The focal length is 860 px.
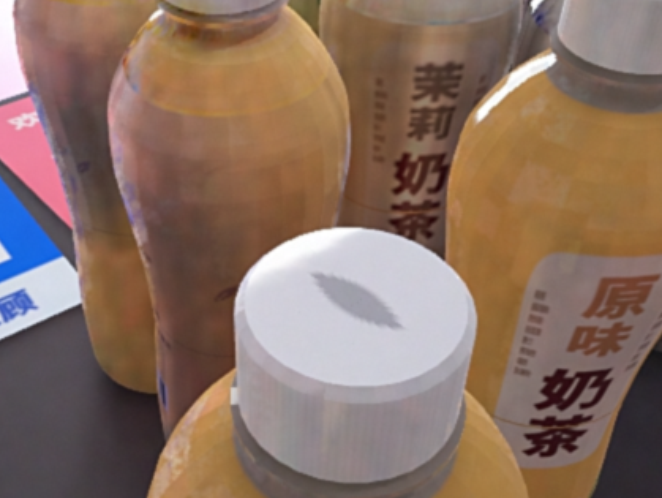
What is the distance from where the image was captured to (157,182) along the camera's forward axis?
0.216m

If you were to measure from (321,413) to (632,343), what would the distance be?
145 millimetres

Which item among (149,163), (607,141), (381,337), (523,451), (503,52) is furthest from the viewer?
(503,52)

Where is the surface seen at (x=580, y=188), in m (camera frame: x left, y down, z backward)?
(-0.054, -0.013, -0.193)

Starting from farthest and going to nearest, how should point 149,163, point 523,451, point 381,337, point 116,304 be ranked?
point 116,304, point 523,451, point 149,163, point 381,337

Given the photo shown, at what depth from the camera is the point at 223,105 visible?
0.678 ft

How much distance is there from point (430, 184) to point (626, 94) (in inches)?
4.76

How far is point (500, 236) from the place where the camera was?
0.206 metres

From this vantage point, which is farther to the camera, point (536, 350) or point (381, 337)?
point (536, 350)

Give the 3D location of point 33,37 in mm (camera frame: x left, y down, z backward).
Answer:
(88, -62, -255)

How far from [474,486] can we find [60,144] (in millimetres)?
203

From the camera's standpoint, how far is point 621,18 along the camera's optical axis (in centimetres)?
18.1

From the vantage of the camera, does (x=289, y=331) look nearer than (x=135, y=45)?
Yes

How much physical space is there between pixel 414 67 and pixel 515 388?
0.339ft

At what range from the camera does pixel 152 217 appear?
8.86 inches

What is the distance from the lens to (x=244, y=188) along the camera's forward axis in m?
0.215

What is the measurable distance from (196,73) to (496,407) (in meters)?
0.123

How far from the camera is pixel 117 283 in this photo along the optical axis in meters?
0.317

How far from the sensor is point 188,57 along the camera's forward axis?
0.207 meters

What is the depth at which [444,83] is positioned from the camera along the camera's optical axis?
27.7cm

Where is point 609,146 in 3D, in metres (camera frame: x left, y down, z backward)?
(-0.060, -0.022, -0.192)

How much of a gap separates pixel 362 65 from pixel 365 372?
7.54 inches

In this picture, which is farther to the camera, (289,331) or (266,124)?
(266,124)
